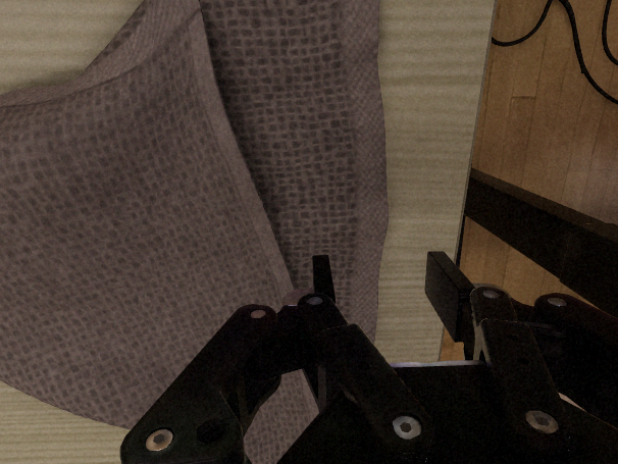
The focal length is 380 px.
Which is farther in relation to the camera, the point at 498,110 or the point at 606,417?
the point at 498,110

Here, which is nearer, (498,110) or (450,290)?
(450,290)

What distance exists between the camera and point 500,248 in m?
1.013

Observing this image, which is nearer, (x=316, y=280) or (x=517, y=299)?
(x=316, y=280)

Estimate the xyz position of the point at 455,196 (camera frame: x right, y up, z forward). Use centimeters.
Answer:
(7.5, 1.8, 19.6)

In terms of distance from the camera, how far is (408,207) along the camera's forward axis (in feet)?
0.643

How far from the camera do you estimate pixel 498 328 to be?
100mm

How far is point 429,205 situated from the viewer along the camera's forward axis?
19.7 centimetres

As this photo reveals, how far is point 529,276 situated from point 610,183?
30.5 cm

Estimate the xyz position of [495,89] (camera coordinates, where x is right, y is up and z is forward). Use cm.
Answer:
(42.0, 32.3, 86.7)

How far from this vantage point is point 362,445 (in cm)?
7.6

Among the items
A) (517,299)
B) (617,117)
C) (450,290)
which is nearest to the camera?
(450,290)

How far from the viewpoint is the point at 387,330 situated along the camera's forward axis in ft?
0.731

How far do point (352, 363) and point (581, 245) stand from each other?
1.634ft

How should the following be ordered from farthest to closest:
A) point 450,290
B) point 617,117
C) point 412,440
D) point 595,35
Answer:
1. point 617,117
2. point 595,35
3. point 450,290
4. point 412,440

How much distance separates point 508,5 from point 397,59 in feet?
2.771

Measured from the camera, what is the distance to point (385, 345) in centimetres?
22.7

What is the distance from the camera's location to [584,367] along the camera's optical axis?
11.8 cm

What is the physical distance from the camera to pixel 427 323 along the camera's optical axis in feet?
0.732

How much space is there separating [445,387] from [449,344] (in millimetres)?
1124

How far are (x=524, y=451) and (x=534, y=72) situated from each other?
3.287 ft

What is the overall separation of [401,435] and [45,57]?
0.623 feet

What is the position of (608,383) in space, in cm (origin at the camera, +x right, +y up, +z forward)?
(8.1, -4.1, 10.4)
